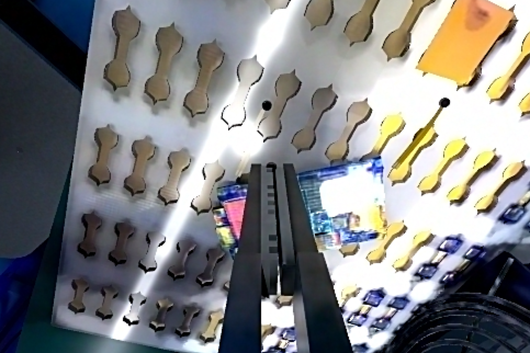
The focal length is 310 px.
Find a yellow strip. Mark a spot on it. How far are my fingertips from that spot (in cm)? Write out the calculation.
Where the fingertips would meet: pixel (272, 179), depth ≈ 11.1 cm
Yellow strip: pixel (447, 102), depth ≈ 11.6 cm
Forward = object depth − fingertip depth = 11.6 − 11.1 = 0.5 cm
Right of the fingertips ≈ 6.6 cm
Down from the fingertips ≈ -2.8 cm
Total distance = √(forward² + right² + down²) = √(0.5² + 6.6² + (-2.8)²) = 7.2 cm
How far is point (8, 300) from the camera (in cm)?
93.3
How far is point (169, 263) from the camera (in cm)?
15.5
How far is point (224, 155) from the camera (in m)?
0.128
